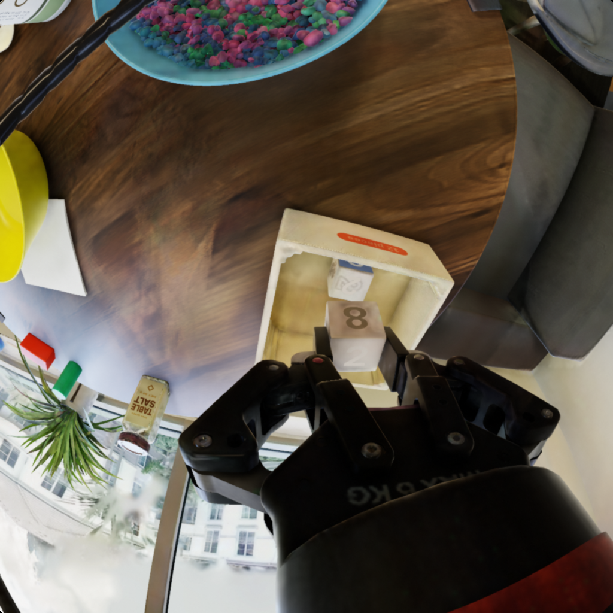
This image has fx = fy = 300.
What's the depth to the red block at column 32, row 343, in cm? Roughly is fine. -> 33 cm.
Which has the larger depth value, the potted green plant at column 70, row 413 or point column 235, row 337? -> The potted green plant at column 70, row 413.
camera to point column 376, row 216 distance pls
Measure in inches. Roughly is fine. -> 9 in.
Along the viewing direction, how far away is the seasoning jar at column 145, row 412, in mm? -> 330 mm.
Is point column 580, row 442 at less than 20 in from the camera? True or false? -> False.
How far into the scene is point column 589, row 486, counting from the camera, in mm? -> 704 mm.
